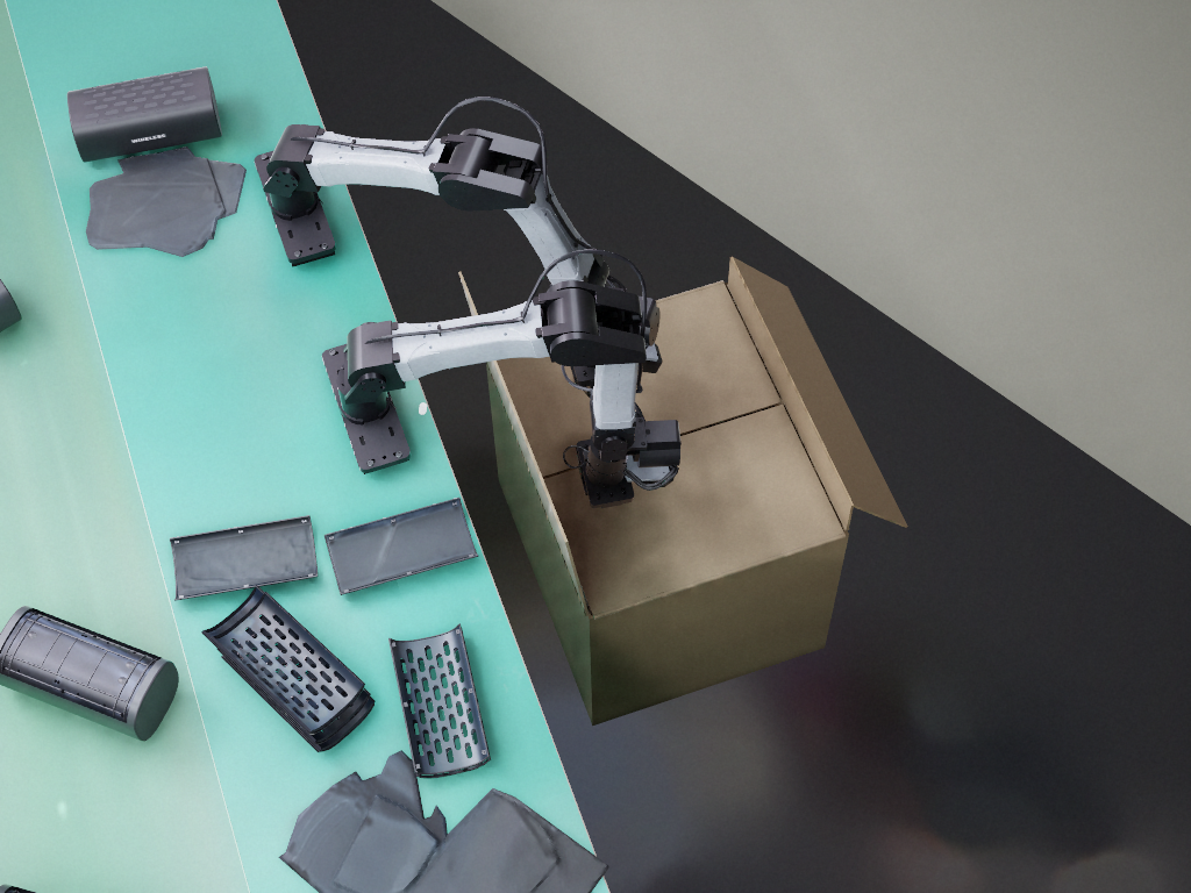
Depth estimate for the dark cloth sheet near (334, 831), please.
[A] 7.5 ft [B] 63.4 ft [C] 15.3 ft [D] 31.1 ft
A
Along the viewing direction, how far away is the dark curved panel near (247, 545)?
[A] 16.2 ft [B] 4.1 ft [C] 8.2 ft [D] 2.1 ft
C
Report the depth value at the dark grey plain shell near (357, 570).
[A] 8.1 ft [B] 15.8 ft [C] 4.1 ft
A
